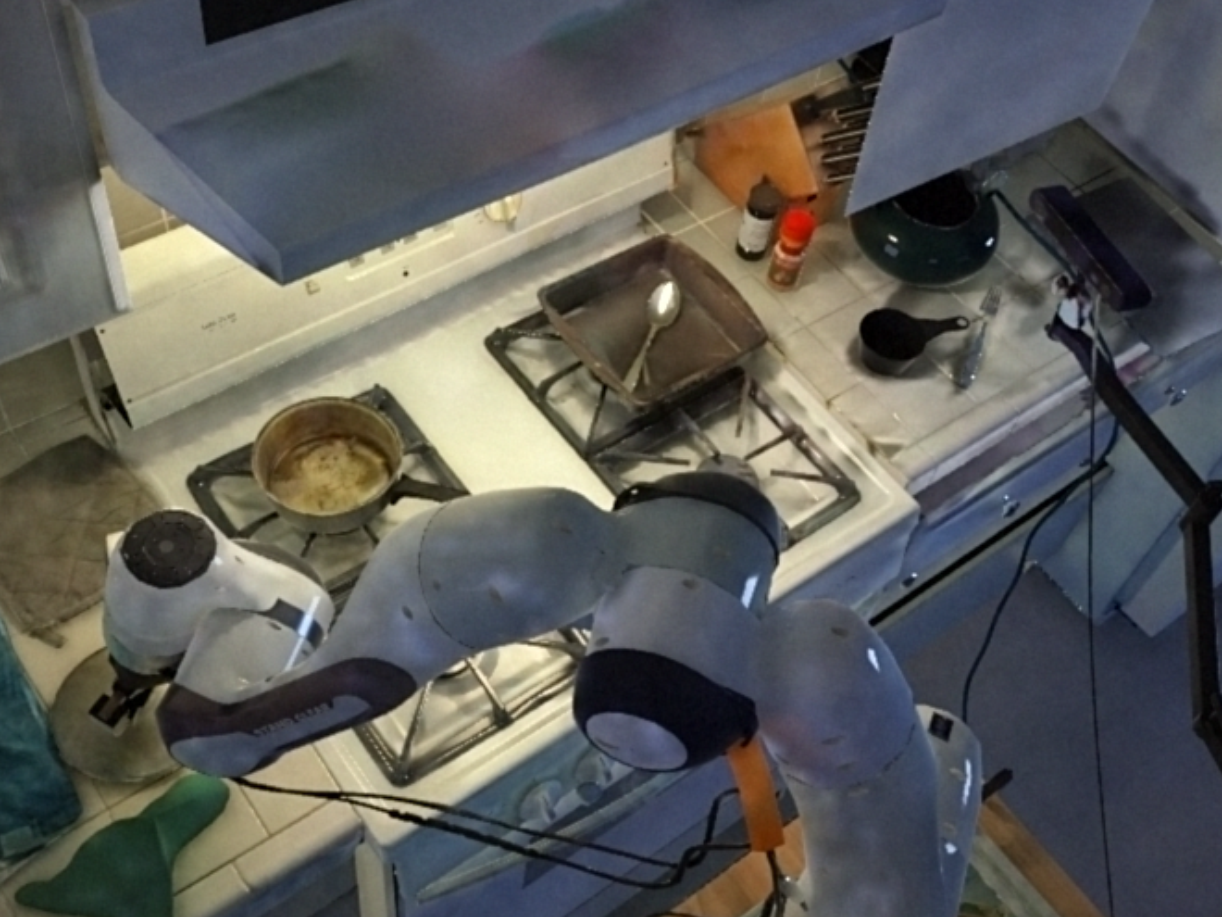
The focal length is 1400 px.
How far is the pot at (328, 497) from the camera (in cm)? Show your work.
Actual size: about 15.1 cm
Edge pixels: (337, 396), (372, 518)
Apparent size = sqrt((372 - 337)^2 + (518 - 396)^2) = 127 px
Distance = focal length * actual size / apparent size = 1400 * 15.1 / 127 = 166.5 cm
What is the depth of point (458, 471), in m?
1.661
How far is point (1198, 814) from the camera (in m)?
2.578
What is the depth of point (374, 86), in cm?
102.1
